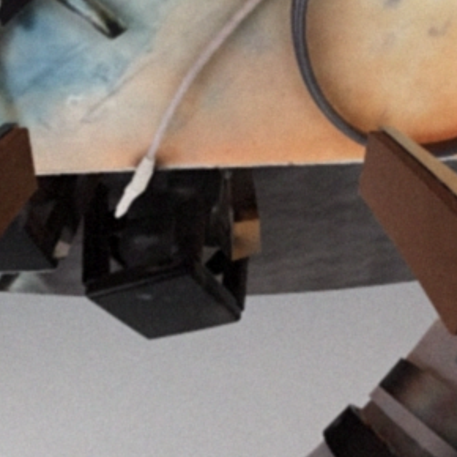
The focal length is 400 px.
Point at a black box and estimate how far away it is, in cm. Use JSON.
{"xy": [152, 306], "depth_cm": 99.8}
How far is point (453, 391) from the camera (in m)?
0.119
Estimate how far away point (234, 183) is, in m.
1.064
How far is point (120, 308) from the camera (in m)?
1.008
